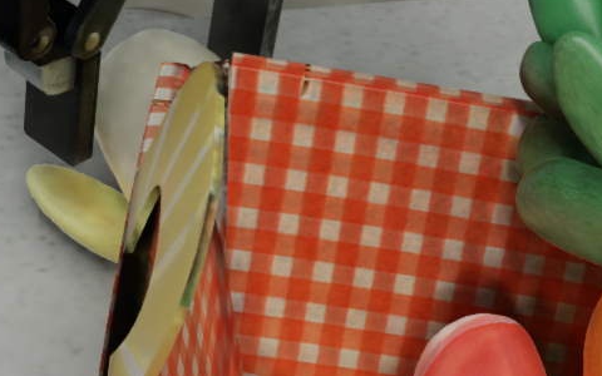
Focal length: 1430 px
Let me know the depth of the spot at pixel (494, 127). Roughly 0.348m.
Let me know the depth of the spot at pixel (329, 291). Roughly 0.365m.
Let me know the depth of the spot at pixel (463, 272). Roughly 0.364m.
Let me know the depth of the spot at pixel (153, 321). Roughly 0.240m.
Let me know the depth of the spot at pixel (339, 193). Roughly 0.354m.
